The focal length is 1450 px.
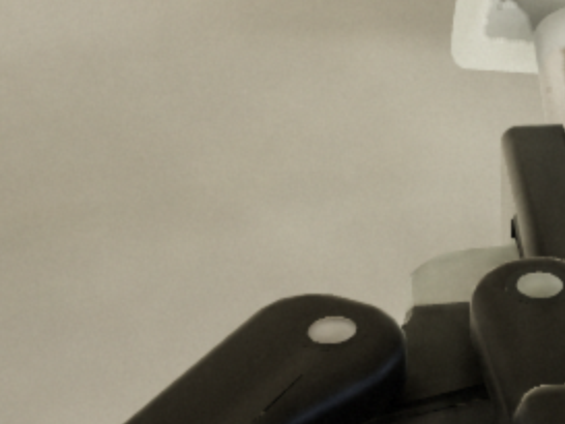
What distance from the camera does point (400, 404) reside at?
0.393 ft

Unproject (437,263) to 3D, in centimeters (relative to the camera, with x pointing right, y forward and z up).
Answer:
(1.5, 14.1, -0.5)

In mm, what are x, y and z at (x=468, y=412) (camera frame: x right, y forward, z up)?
(16, 121, -17)

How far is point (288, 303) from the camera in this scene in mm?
125

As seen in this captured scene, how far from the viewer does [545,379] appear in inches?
4.38

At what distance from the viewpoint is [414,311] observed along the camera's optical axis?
134mm

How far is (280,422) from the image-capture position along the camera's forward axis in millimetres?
110

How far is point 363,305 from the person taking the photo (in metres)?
0.124

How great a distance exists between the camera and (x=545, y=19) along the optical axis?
7.01 inches

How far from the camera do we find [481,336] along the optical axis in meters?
0.121

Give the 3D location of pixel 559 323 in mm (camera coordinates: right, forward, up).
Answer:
(23, 119, -9)

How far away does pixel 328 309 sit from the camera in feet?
0.406
